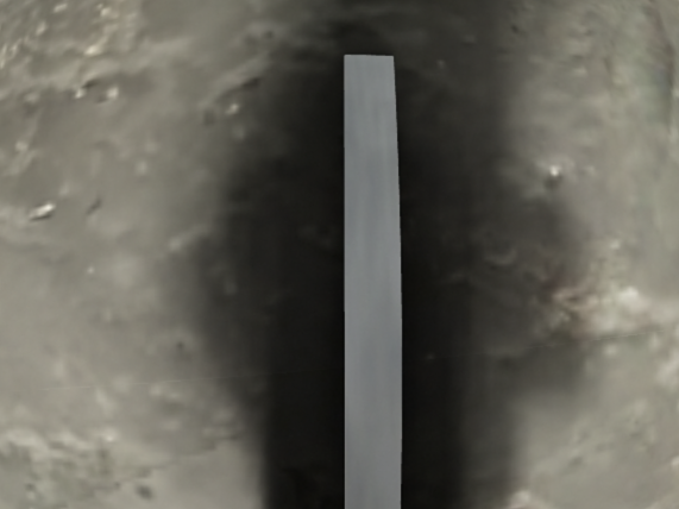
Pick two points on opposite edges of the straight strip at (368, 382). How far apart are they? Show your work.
Actual size ~ 1.4 cm
Edges: (345, 382), (401, 382)
Size in pixels = 401 - 345 = 56 px
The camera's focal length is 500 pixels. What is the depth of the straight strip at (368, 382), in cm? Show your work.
Distance = focal length * actual size / size in pixels = 500 * 1.4 / 56 = 12.5 cm
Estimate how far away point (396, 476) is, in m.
0.121
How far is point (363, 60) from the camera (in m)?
0.129
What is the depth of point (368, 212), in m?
0.126
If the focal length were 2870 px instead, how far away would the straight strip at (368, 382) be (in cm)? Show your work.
Distance = focal length * actual size / size in pixels = 2870 * 1.4 / 56 = 71.7 cm
